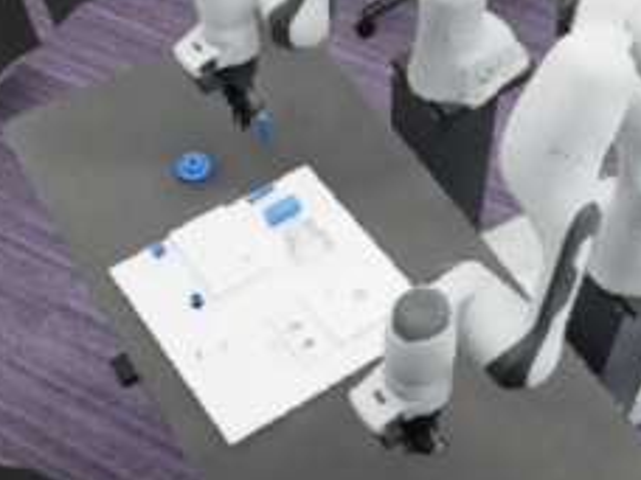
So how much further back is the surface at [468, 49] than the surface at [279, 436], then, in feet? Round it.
1 foot
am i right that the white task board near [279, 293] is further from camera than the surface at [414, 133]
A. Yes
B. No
B
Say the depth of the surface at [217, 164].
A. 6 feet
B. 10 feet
A
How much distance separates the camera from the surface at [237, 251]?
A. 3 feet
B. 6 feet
B
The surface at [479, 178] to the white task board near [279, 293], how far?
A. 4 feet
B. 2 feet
B
